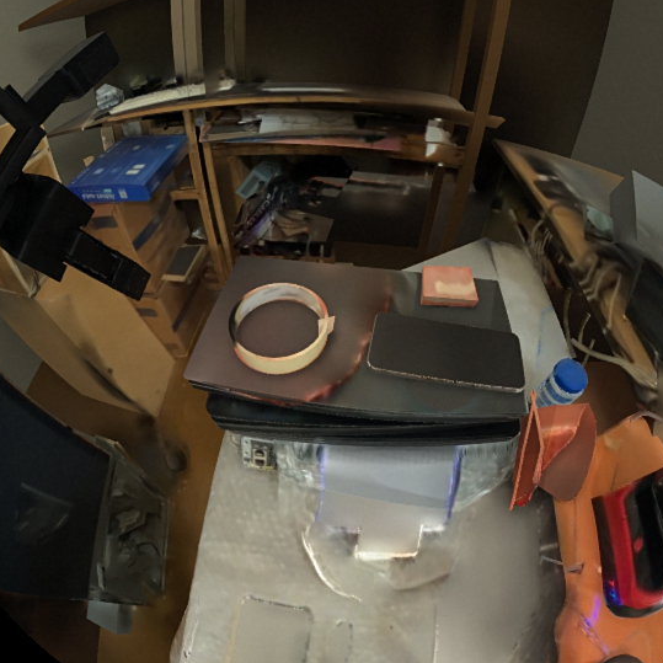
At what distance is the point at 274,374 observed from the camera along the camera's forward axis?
0.32 metres

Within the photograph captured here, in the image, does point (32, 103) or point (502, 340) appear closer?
point (32, 103)

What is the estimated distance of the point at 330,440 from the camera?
35.3cm

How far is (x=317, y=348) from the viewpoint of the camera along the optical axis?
1.050 feet

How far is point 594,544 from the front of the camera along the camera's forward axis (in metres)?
0.22

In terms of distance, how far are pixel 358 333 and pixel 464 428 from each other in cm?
15.9

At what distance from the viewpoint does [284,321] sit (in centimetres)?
35.9

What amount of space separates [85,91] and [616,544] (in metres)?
0.56

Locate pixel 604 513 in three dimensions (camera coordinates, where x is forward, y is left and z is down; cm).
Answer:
(22.0, -25.5, 19.4)

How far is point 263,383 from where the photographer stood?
0.31 metres

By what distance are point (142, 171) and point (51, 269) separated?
849mm

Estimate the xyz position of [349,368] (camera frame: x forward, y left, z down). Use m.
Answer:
(0.322, -0.017, 0.035)

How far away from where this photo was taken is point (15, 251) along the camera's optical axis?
5.27 inches

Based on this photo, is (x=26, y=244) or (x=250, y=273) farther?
(x=250, y=273)

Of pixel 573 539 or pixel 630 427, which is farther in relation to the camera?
pixel 630 427

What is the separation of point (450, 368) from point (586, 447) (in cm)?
17.6

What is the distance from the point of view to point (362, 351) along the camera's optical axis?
33.3 centimetres
